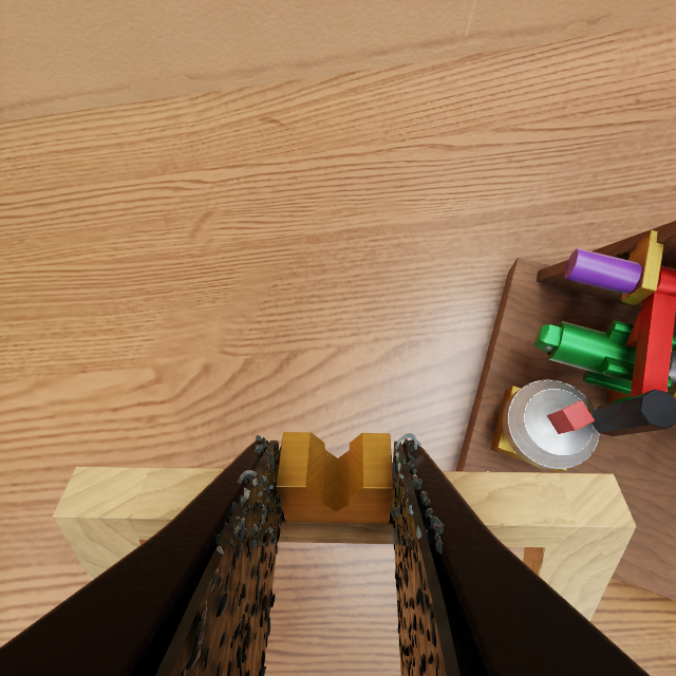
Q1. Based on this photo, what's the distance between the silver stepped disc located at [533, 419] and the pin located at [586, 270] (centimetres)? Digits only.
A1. 7.4

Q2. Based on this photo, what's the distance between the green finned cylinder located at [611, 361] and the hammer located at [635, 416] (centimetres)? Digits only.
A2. 3.1

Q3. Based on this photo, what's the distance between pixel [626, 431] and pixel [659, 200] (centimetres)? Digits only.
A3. 22.1

